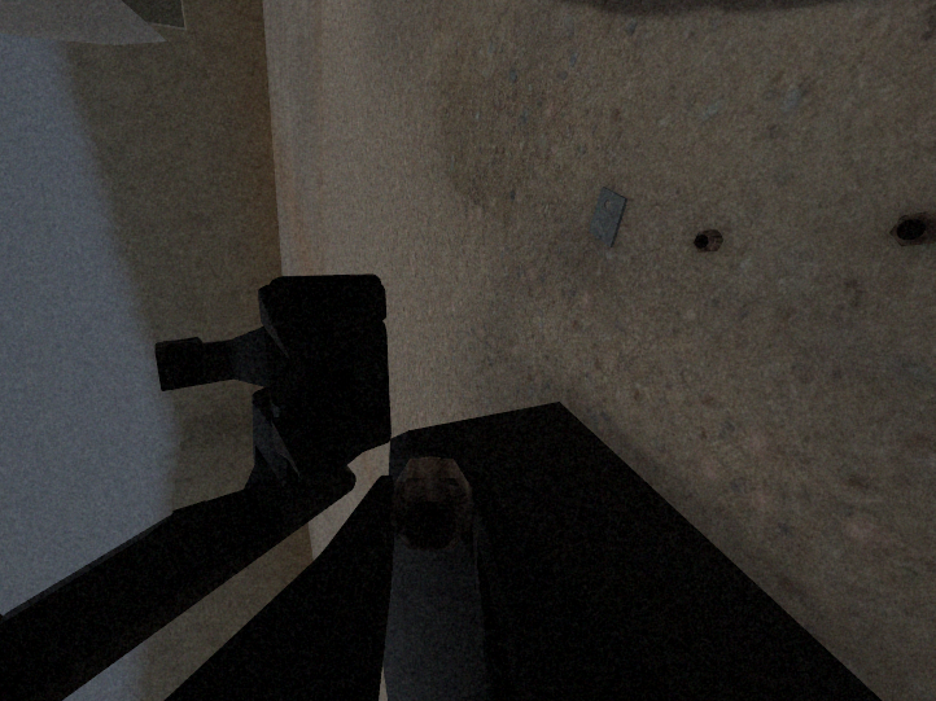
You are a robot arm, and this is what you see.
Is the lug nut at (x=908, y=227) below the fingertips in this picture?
no
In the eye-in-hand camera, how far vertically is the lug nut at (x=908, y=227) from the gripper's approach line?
3.0 cm up
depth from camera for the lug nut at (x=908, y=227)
approximately 26.6 cm
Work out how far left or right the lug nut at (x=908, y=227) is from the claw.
30.0 cm right
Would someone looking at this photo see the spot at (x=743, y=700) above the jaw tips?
no
